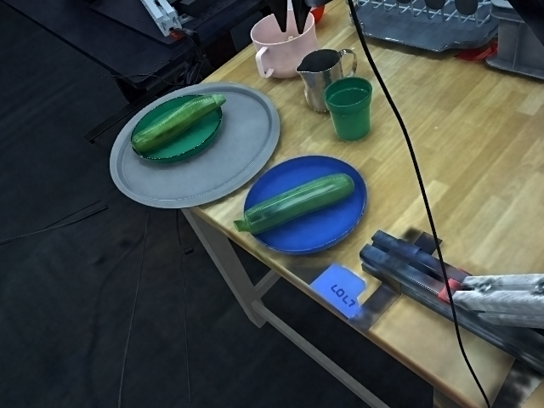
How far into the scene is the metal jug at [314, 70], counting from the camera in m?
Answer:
roughly 0.843 m
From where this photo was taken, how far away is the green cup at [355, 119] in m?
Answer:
roughly 0.722 m
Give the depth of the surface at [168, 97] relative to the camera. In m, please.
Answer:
roughly 0.977 m
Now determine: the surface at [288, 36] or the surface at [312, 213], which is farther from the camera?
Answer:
the surface at [288, 36]
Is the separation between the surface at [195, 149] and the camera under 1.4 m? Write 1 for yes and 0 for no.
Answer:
1
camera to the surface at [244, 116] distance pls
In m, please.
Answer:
roughly 0.881 m
